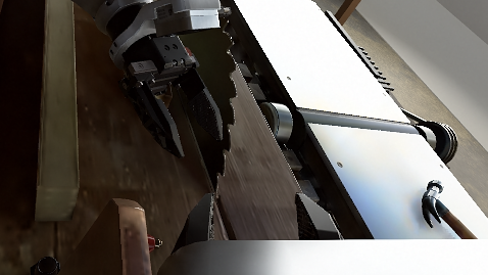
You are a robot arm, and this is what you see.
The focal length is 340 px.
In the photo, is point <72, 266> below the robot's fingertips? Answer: Yes
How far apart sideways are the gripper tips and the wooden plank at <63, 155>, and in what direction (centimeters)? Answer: Left 15.2 centimeters
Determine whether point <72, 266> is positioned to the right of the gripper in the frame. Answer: No
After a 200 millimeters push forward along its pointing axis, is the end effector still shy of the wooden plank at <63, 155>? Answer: No
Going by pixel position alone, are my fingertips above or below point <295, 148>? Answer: Below
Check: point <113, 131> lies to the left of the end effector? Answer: Yes
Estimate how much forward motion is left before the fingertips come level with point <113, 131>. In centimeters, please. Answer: About 24.7 centimeters
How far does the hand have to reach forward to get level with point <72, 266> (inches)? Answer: About 0.8 inches
